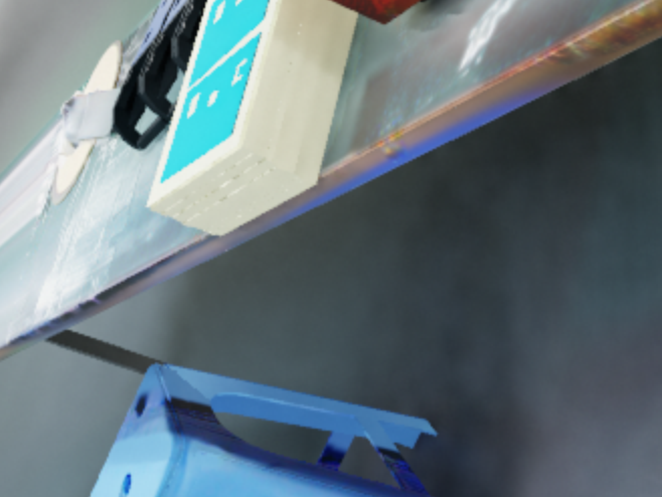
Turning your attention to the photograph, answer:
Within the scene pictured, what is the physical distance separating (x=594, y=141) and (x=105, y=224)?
3.013 ft

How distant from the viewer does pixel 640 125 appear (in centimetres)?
180.2

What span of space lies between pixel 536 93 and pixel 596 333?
1.190 meters

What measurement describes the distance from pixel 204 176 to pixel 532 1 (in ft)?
0.848

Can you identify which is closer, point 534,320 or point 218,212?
point 218,212

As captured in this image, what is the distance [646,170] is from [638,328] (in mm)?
233

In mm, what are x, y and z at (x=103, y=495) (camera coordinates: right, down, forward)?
(-322, 350, 1836)

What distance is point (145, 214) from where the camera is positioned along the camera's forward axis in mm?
1076

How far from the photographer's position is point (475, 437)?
190.6cm

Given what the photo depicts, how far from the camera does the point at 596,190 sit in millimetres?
1845

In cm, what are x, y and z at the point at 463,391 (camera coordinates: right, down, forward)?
(20.0, 21.6, 198.2)

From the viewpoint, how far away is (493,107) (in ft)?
1.973

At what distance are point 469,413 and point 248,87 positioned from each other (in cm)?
128.9

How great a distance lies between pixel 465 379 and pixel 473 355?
0.039 m

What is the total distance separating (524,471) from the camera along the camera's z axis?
1766 mm

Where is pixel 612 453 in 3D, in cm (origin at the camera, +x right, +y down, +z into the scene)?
(34.3, 25.0, 161.0)

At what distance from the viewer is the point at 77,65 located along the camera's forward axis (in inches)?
67.56

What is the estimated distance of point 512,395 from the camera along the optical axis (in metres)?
1.858

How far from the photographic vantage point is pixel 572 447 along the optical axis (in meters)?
1.688
